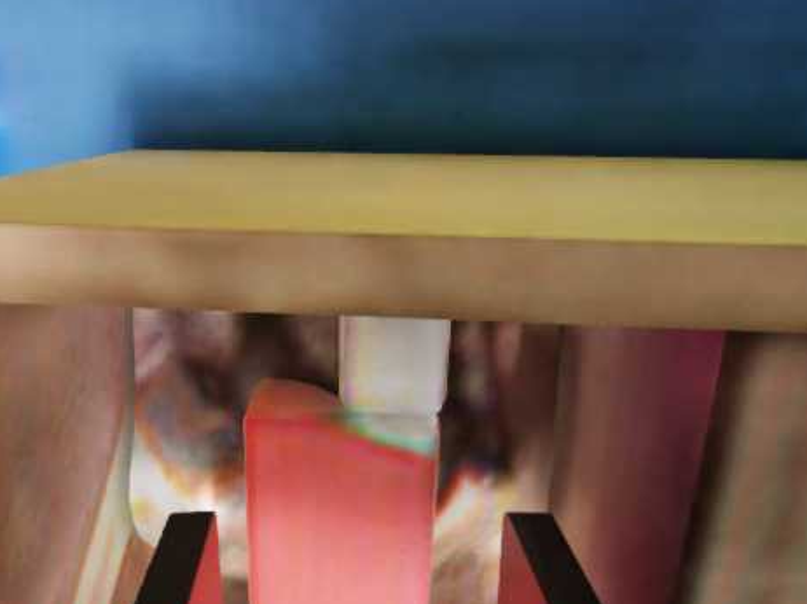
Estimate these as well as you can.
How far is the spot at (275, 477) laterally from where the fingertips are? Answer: left by 1.4 centimeters
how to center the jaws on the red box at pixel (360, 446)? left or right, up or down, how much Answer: right by 0.0 centimeters, then up by 1.3 centimeters
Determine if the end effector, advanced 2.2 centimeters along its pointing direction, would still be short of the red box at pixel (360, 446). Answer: no
